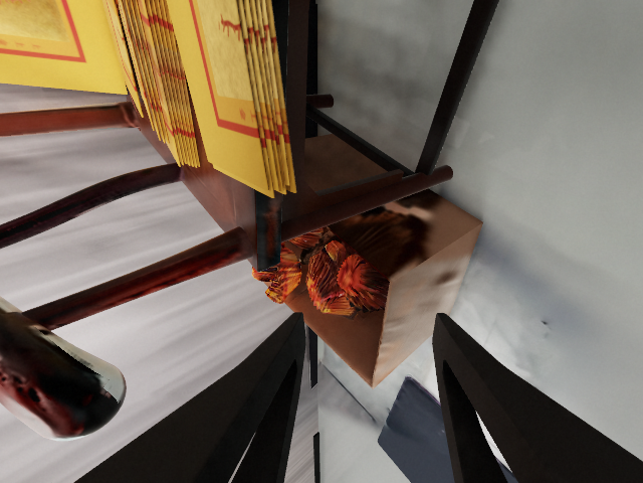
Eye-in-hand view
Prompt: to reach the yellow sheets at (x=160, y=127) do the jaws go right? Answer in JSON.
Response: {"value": false}

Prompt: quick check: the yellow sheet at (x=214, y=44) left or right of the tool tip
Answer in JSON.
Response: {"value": "left"}

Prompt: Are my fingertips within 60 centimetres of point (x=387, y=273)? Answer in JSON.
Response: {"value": true}

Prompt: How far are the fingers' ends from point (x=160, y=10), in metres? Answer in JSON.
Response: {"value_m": 0.372}

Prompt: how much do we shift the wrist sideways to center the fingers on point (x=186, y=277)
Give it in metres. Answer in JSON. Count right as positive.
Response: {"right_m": -0.200}

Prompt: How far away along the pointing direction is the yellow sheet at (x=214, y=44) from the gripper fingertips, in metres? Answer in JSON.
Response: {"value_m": 0.187}

